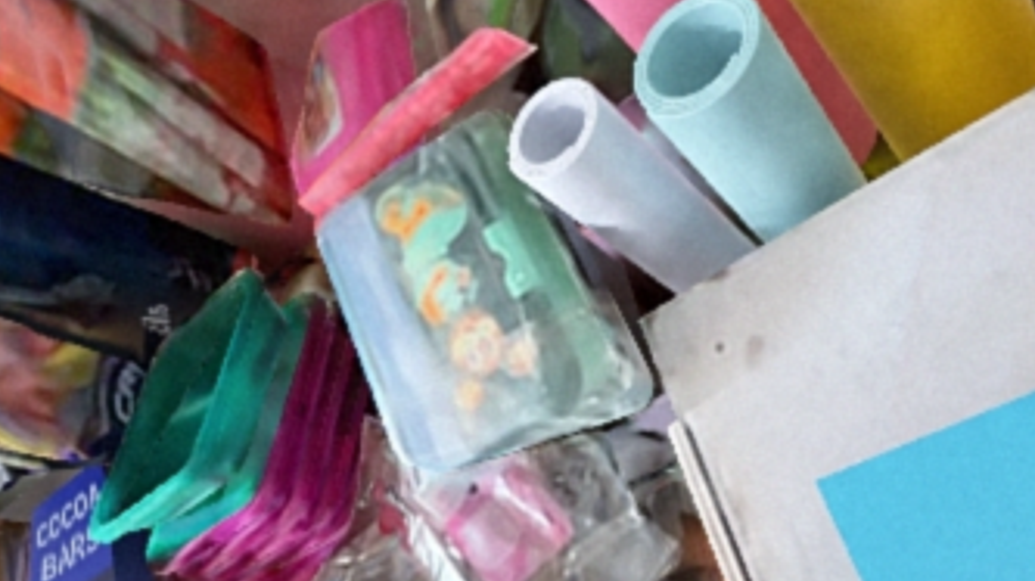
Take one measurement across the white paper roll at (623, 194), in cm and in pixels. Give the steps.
Real size ≈ 4.0 cm
Opposite edges: (591, 229), (661, 154)
Size in the image = √((661 − 591)² + (229 − 154)²) = 103 px
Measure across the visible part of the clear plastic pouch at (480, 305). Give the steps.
Real size ≈ 17.1 cm
Opposite edges: (405, 90), (530, 446)
Size in the image = √((530 − 405)² + (446 − 90)²) = 377 px
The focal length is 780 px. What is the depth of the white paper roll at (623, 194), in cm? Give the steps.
Distance = focal length × real size / size in the image = 780 × 4.0 / 103 = 30.3 cm
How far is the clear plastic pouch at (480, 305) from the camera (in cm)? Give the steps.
Distance = focal length × real size / size in the image = 780 × 17.1 / 377 = 35.4 cm
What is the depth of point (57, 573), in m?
0.606
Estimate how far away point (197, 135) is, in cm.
52.8
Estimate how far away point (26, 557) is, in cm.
71.3
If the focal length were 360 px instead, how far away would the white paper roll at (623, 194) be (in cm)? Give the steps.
Distance = focal length × real size / size in the image = 360 × 4.0 / 103 = 14.0 cm
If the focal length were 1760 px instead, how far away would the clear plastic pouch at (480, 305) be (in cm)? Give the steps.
Distance = focal length × real size / size in the image = 1760 × 17.1 / 377 = 79.8 cm
